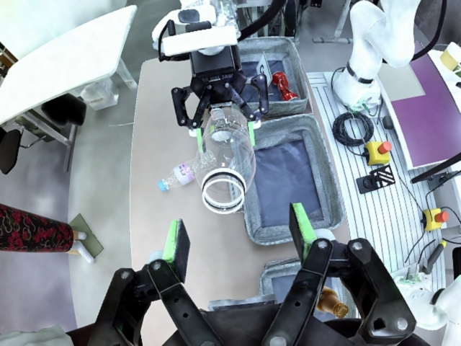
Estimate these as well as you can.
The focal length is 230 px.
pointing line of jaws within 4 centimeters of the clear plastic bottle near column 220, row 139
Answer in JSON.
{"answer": true}

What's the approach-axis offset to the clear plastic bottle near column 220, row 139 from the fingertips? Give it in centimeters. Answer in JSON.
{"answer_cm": 10.6}

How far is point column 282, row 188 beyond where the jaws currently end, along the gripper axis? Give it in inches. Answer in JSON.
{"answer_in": 14.7}

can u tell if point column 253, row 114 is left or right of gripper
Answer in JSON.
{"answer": "right"}

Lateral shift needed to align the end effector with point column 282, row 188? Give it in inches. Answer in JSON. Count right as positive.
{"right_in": 5.5}

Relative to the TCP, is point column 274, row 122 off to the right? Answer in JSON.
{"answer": true}

